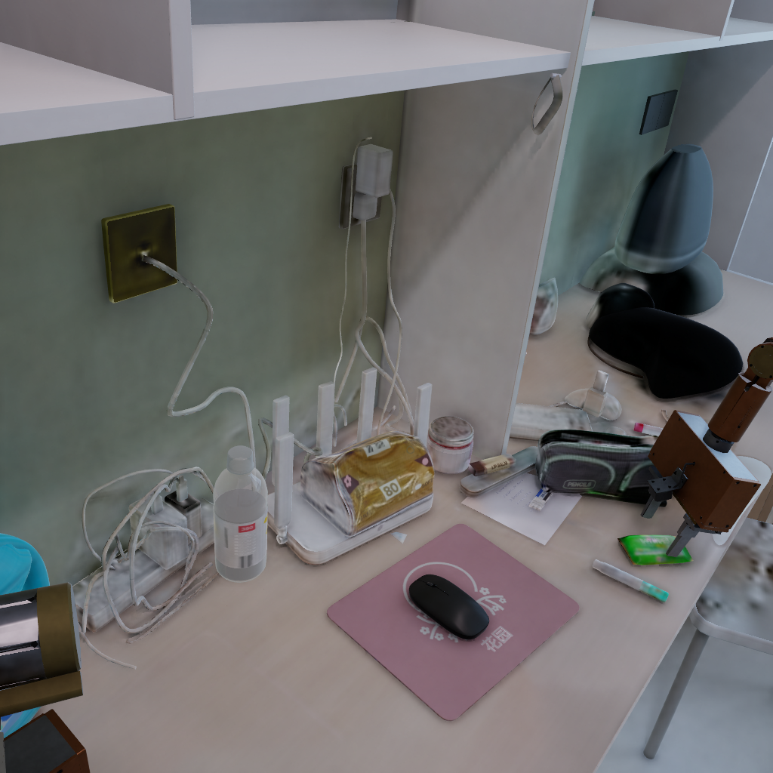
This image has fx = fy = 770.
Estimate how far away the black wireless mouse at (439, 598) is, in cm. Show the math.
Real size ≈ 11.0 cm
Edge pixels: (415, 580), (483, 632)
Size in the image = √((483 − 415)² + (632 − 580)²) = 86 px
Depth = focal length × real size / size in the image = 770 × 11.0 / 86 = 98.5 cm
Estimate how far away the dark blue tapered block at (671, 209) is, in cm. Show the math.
Real size ≈ 31.8 cm
Edge pixels: (648, 273), (696, 144)
Size in the image = √((696 − 648)² + (273 − 144)²) = 138 px
Depth = focal length × real size / size in the image = 770 × 31.8 / 138 = 177.4 cm
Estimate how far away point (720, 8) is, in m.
1.365
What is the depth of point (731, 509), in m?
0.986
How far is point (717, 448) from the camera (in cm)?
101.1
